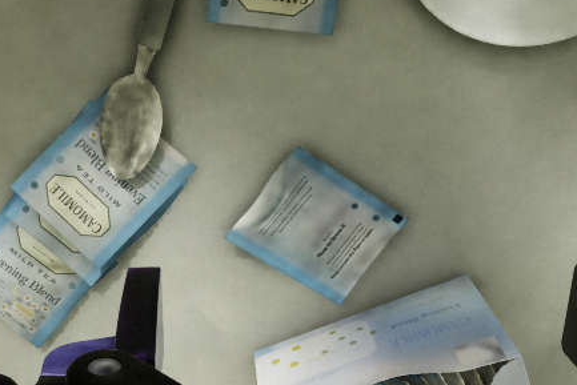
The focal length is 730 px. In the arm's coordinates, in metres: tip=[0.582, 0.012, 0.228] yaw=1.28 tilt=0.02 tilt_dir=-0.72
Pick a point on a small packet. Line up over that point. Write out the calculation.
Small packet: at (296, 232)
Where the gripper would land: (261, 91)
Offset right in the picture ≈ 0.020 m
Offset up in the picture ≈ -0.078 m
Picture right, in the arm's axes = (cos(yaw), sin(yaw)) = (cos(1.28), sin(1.28)) = (0.287, 0.958)
Picture up, in the arm's axes = (-sin(yaw), cos(yaw)) = (-0.958, 0.287)
Move = offset right × picture right + offset up × picture up = 0.020 × (0.287, 0.958) + (-0.078) × (-0.958, 0.287) = (0.080, -0.003) m
Target = tip + move = (0.582, 0.012) + (0.080, -0.003) = (0.662, 0.009) m
Distance to move = √(0.080² + (-0.003)²) = 0.080 m
Lined up already (within 0.02 m)? 0.080 ≥ 0.02, so no
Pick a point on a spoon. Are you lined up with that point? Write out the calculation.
Spoon: at (132, 105)
Where the gripper would land: (261, 91)
Offset right in the picture ≈ -0.067 m
Offset up in the picture ≈ -0.006 m
Picture right, in the arm's axes = (cos(yaw), sin(yaw)) = (cos(1.28), sin(1.28)) = (0.287, 0.958)
Picture up, in the arm's axes = (-sin(yaw), cos(yaw)) = (-0.958, 0.287)
Move = offset right × picture right + offset up × picture up = -0.067 × (0.287, 0.958) + (-0.006) × (-0.958, 0.287) = (-0.013, -0.066) m
Target = tip + move = (0.582, 0.012) + (-0.013, -0.066) = (0.569, -0.054) m
Distance to move = √((-0.013)² + (-0.066)²) = 0.067 m
Lined up (within 0.02 m)? 0.067 ≥ 0.02, so no
